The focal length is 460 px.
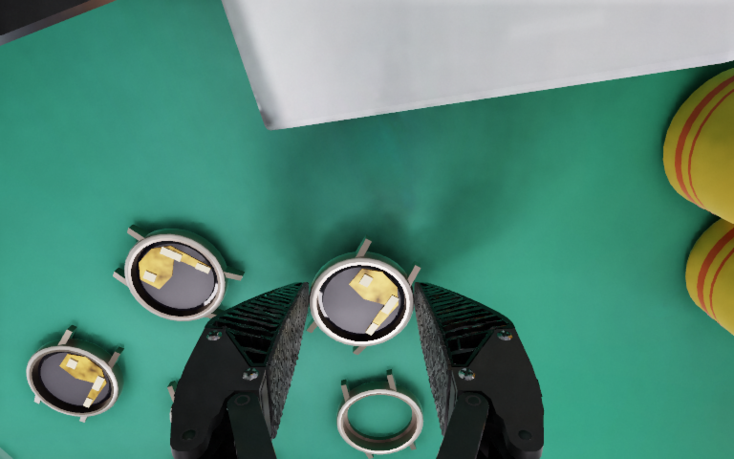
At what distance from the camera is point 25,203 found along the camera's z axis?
0.654ft

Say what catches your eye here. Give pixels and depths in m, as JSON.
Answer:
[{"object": "metal ring", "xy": [395, 442], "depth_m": 0.247}]

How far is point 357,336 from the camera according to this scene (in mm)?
207

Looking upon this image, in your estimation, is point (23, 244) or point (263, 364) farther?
point (23, 244)

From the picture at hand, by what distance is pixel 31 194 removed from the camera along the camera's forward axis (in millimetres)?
198

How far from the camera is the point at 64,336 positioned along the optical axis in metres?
0.219

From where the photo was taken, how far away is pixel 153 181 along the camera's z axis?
0.641 ft

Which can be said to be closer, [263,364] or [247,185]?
[263,364]

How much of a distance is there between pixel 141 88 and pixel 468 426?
0.547 feet

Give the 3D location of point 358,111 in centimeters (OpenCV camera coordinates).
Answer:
(-0.1, -1.8, 7.0)

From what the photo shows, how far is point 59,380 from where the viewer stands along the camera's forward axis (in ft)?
0.753

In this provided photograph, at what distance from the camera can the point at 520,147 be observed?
18.9 centimetres

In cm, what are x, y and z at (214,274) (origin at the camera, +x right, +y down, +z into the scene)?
(-6.8, 2.0, 20.7)

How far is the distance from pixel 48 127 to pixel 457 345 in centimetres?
17.9

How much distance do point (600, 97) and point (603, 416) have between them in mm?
167

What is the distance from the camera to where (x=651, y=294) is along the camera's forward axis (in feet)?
0.709

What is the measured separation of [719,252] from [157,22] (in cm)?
23.8

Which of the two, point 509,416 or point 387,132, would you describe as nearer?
point 509,416
